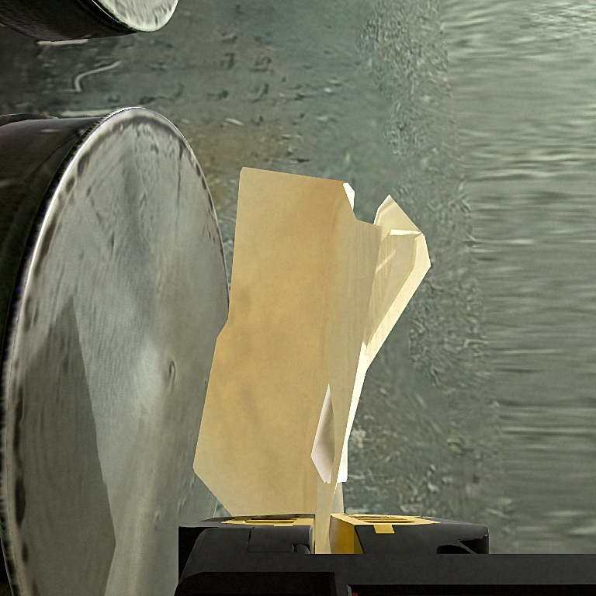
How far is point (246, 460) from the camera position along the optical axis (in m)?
0.26

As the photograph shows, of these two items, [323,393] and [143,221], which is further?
[143,221]

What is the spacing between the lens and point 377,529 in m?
0.10

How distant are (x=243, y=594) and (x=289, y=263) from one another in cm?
16.3

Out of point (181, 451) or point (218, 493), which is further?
point (181, 451)

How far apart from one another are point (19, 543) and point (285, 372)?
0.420 feet

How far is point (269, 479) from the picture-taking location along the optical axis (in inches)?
9.81

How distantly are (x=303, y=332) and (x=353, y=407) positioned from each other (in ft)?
0.32

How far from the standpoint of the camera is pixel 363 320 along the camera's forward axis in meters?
0.12

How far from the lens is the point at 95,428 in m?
0.28

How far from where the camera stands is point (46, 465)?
0.23m

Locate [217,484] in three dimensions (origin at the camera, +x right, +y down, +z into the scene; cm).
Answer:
(-4.4, 10.3, 28.5)

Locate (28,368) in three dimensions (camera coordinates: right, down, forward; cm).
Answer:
(-11.3, 2.9, 21.7)

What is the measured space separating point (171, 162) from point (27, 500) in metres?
0.26

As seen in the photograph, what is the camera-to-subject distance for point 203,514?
47.8 centimetres

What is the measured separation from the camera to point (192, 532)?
9.4 centimetres

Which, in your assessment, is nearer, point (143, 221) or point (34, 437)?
point (34, 437)

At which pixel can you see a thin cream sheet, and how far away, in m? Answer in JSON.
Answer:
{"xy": [305, 291], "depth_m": 0.218}
